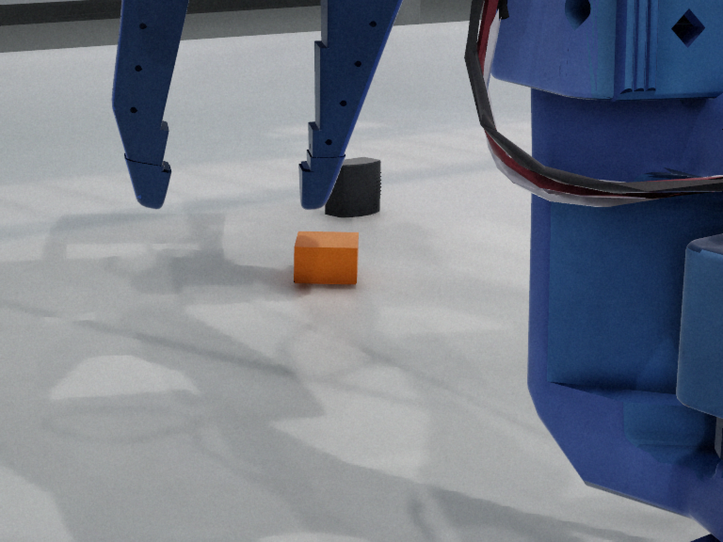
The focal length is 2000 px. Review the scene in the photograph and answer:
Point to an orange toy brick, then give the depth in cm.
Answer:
(318, 255), 50.2 cm

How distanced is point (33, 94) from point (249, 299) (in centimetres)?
39.1

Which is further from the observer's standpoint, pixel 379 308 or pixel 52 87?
pixel 52 87

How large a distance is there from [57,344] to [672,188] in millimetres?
250

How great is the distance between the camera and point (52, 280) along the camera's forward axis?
1.658 feet

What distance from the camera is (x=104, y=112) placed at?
0.804 meters

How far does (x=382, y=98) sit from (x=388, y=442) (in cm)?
49.7

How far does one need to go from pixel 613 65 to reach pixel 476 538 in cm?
10.6

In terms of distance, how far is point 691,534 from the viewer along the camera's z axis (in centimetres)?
33.0

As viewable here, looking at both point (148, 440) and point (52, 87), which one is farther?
point (52, 87)

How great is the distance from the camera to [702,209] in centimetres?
26.6

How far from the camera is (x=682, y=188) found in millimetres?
216

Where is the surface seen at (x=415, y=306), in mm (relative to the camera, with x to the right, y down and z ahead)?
(13, 9, 485)

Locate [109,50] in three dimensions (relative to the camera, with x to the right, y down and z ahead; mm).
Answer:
(-130, -114, 1028)

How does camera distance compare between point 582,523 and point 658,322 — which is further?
point 582,523

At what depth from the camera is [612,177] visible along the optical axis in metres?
0.264

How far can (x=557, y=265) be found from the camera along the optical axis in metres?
0.275

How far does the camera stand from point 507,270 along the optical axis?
1.729 feet
